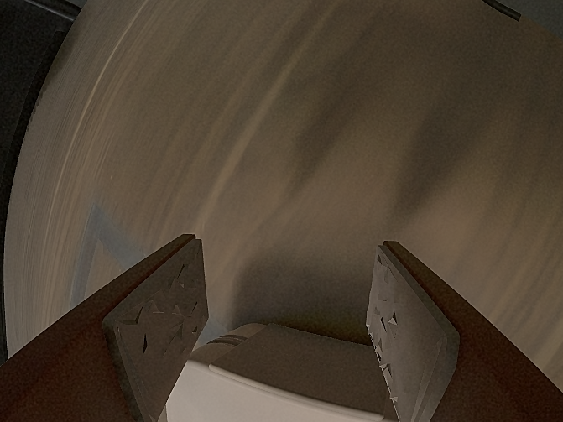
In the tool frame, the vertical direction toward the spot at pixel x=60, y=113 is up.
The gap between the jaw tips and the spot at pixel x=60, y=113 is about 30.0 cm.
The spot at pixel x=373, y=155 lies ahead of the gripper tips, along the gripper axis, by 5.5 cm.
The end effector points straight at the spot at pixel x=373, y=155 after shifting 3.3 cm right and 3.1 cm up.
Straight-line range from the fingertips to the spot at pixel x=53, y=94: 34.9 cm.
